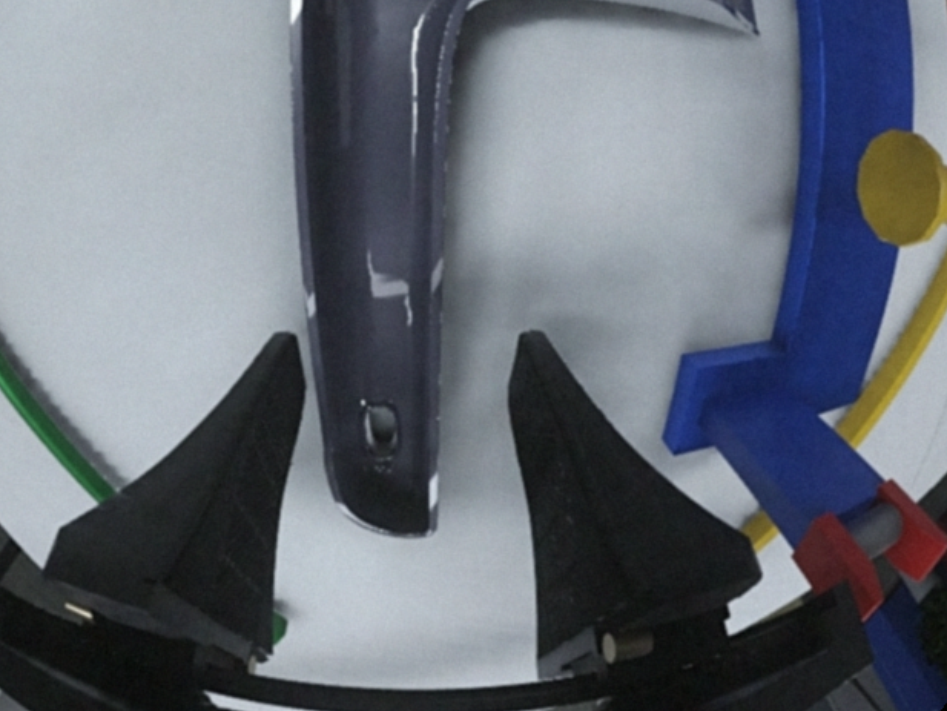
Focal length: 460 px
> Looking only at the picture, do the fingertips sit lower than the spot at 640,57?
Yes.
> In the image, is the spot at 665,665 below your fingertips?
Yes.
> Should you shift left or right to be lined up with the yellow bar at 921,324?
Right, as far as I can tell.
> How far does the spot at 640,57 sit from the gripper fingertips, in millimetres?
The gap is 97 mm.
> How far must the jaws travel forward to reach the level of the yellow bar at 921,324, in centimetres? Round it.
About 1 cm along the axis.
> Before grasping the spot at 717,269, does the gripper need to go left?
No.
